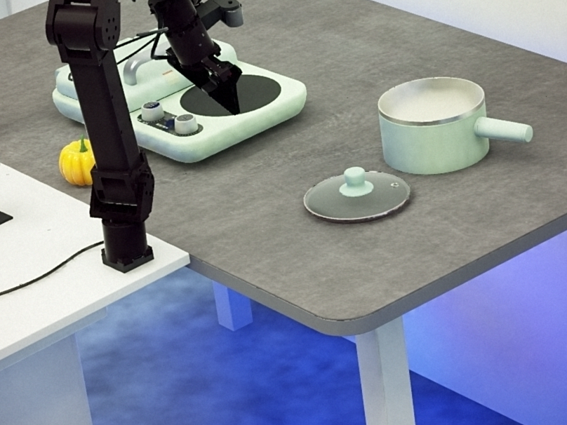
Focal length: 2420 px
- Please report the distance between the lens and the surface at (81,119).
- around 3.84 m
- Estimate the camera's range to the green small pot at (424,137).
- around 3.54 m
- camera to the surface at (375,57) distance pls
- around 3.99 m
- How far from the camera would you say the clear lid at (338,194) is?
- around 3.50 m
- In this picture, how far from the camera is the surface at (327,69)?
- around 3.97 m
